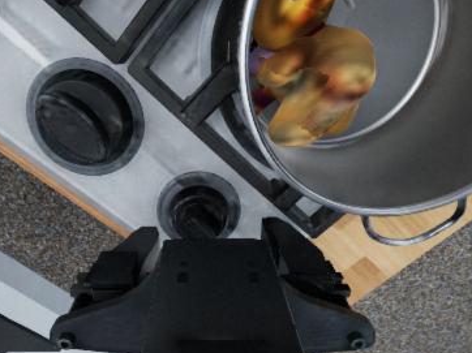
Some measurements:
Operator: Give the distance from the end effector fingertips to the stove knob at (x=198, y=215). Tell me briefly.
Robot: Around 0.8 in, I'd say.
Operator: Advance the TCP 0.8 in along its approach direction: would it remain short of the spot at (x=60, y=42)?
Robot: yep
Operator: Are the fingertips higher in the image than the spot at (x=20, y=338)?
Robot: Yep.
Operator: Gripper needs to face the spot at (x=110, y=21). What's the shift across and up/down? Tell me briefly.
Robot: Roughly 1.8 in to the left and 3.6 in up.
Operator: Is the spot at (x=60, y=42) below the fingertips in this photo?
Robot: Nope.
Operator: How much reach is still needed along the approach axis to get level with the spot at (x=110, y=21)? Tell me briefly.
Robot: About 1.4 in, forward only.
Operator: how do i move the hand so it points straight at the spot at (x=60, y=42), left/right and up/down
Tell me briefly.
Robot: That's 2.8 in to the left and 3.3 in up.
